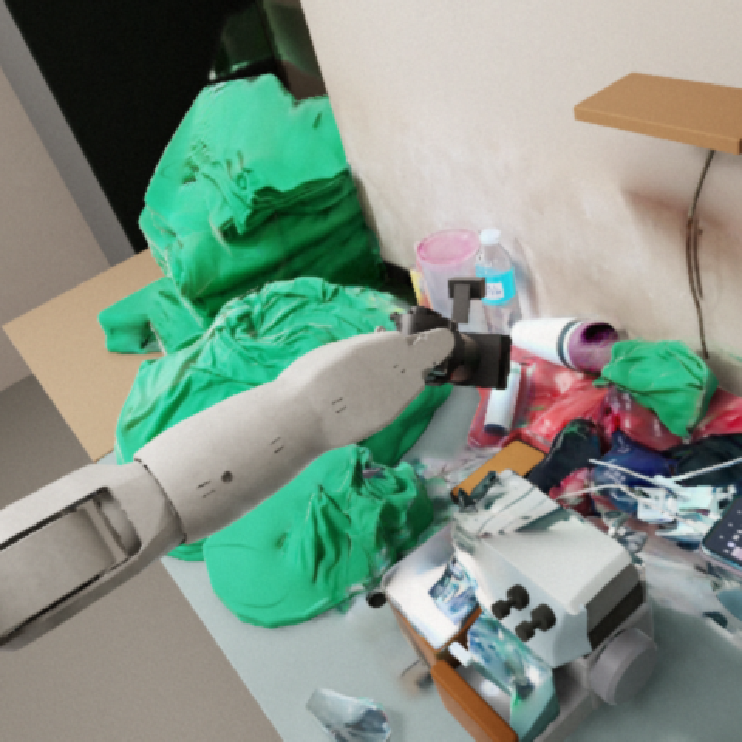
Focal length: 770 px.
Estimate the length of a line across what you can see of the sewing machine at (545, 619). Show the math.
Physical size ≈ 27.0 cm
Endpoints: (463, 490), (600, 706)
Size in the image = √((600 − 463)² + (706 − 490)²) = 256 px
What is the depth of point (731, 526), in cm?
76.6
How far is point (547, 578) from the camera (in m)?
0.708
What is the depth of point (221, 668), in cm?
181.7
